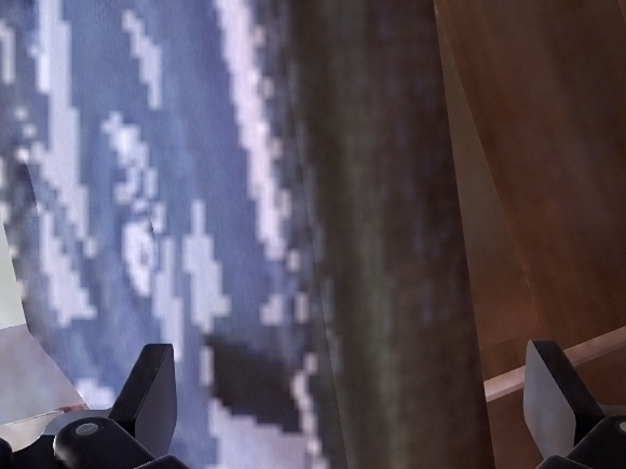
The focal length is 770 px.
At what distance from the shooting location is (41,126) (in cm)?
32.0

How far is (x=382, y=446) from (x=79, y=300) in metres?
0.204

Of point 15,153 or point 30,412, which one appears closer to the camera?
point 15,153

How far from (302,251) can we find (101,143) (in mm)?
117

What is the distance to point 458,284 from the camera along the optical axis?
5.90 inches

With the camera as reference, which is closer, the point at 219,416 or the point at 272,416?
the point at 272,416

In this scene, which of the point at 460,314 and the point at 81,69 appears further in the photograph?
the point at 81,69

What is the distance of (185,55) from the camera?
0.160 metres

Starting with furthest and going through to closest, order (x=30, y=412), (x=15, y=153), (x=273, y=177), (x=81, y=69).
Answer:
(x=30, y=412) > (x=15, y=153) > (x=81, y=69) > (x=273, y=177)

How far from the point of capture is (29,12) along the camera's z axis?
311mm

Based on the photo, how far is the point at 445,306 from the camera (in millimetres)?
147

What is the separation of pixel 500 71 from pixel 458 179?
53.6cm

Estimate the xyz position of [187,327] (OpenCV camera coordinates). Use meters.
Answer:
(-0.031, 0.023, 0.193)

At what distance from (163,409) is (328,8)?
96mm

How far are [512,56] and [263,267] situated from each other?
2.085 feet

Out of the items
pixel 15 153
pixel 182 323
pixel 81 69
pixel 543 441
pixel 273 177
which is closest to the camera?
pixel 273 177

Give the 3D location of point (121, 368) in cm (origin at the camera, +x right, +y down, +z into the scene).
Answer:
(-6.6, 4.6, 26.7)

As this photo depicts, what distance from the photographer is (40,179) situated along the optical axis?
347 mm

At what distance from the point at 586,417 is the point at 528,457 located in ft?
0.252

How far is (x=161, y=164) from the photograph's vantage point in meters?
0.186

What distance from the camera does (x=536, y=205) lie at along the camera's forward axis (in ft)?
2.408

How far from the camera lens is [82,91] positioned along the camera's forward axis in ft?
0.787

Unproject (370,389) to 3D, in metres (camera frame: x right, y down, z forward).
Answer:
(0.011, 0.029, 0.142)
